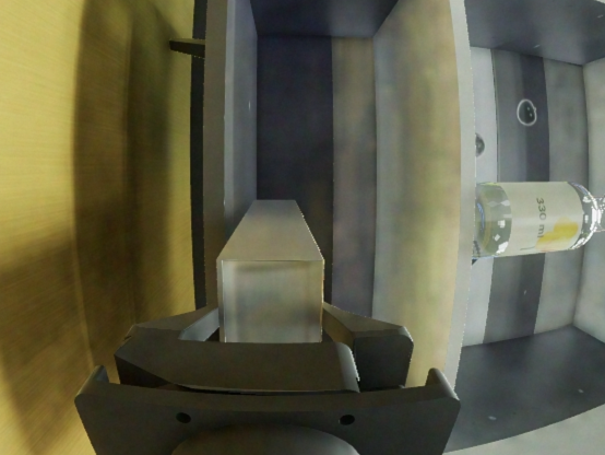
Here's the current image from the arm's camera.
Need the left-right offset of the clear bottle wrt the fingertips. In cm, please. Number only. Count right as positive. +21.8
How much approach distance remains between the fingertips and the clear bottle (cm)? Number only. 8.4
